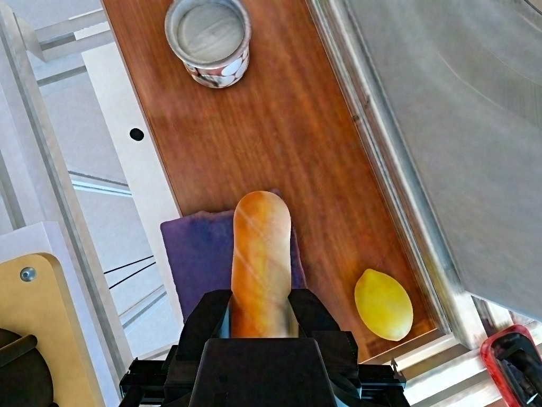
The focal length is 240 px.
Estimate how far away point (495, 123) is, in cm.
11.2
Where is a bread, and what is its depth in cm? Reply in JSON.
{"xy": [255, 305], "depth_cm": 11.5}
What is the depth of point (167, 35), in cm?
18.0
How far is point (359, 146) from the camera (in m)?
0.217
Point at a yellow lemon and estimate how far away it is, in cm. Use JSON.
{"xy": [393, 316], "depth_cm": 17.0}
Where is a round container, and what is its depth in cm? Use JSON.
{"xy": [194, 34], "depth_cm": 19.1}
